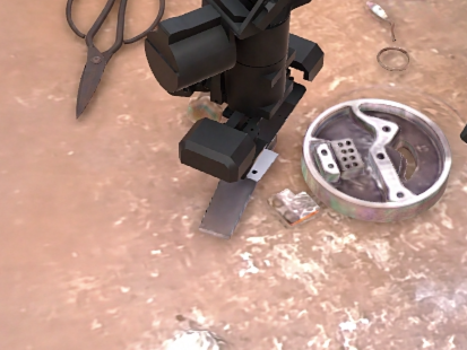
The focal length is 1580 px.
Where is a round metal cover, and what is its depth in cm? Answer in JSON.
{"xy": [365, 171], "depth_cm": 156.1}
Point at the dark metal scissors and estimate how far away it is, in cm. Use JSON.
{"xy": [92, 70], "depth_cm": 162.6}
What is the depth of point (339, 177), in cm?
155.0
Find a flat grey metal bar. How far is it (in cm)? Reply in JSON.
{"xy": [216, 217], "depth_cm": 150.3}
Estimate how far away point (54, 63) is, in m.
1.64
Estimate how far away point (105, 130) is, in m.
1.58
